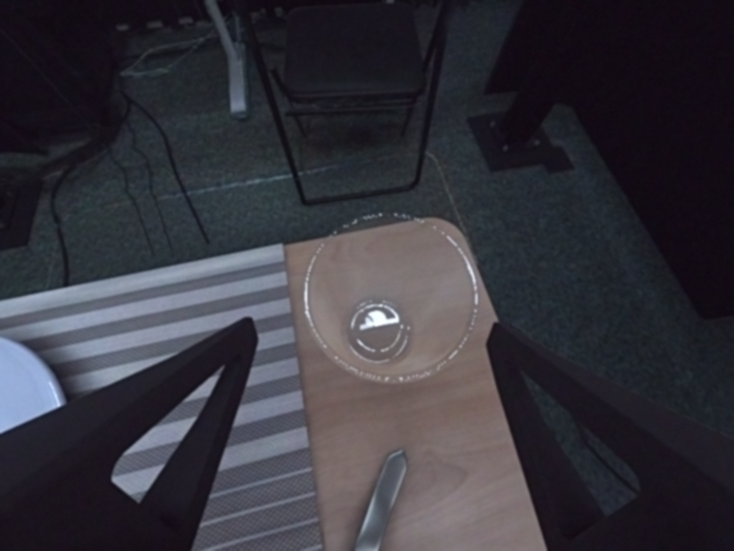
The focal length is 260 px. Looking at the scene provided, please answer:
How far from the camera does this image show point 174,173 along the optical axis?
112.2cm

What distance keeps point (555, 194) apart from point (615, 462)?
96.8cm

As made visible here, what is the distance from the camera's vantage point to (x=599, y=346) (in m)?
0.90

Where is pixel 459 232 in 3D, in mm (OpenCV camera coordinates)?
(80, -37, 226)

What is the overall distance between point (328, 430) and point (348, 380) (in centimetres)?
3.4

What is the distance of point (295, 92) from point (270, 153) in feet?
1.63

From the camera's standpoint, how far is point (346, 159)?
117.1cm

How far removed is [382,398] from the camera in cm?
18.0

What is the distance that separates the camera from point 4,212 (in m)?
1.04

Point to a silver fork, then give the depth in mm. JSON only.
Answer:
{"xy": [377, 509], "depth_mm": 153}

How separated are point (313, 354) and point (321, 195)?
3.300 feet

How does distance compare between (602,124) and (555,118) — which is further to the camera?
(555,118)

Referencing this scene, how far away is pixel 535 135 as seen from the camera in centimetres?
120.6

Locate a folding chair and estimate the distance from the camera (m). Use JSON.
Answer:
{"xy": [368, 52], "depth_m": 0.812}

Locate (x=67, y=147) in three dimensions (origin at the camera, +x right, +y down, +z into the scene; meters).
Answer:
(-1.363, -0.581, 1.182)

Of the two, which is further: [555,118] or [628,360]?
[555,118]

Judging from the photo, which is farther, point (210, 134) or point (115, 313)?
point (210, 134)

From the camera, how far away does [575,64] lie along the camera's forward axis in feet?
2.91

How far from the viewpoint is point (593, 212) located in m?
1.08
